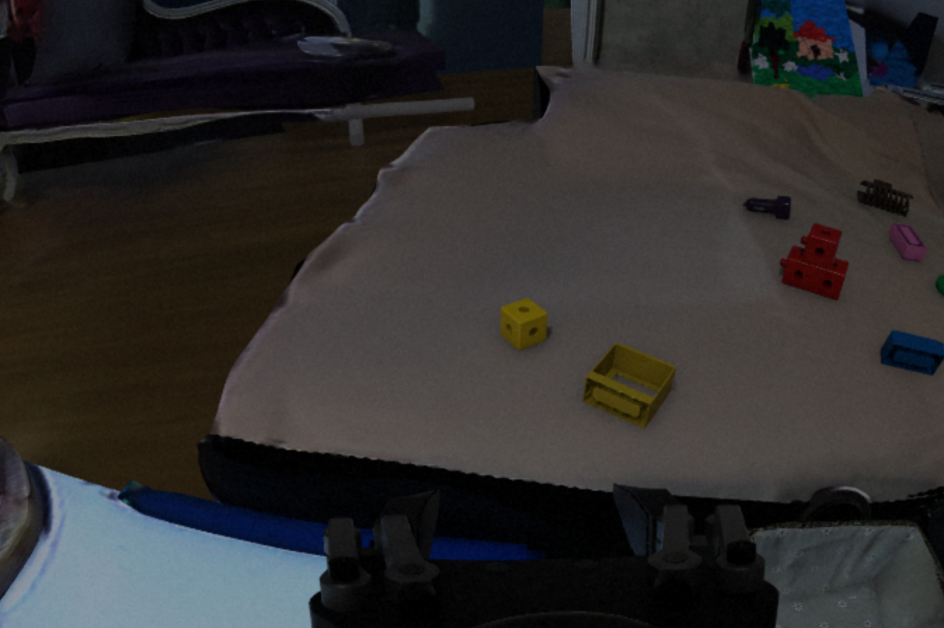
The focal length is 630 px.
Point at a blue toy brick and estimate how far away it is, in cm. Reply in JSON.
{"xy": [901, 345], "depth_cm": 56.0}
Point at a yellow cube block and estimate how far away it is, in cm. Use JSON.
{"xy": [521, 328], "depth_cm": 61.2}
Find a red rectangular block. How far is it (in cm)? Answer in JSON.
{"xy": [800, 274], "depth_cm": 68.1}
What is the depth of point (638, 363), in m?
0.586
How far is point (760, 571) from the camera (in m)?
0.107
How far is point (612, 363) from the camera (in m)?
0.603
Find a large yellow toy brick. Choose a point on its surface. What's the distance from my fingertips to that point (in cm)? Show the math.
Where the fingertips would meet: pixel (526, 494), depth: about 22.1 cm
Large yellow toy brick: pixel (623, 365), depth: about 59.8 cm
Ahead = object depth - fingertip depth = 59.8 - 22.1 = 37.7 cm
Right of the fingertips: about 8.6 cm
Down from the fingertips: about 2.0 cm
Distance = sqrt(ahead^2 + right^2 + down^2) = sqrt(37.7^2 + 8.6^2 + 2.0^2) = 38.7 cm
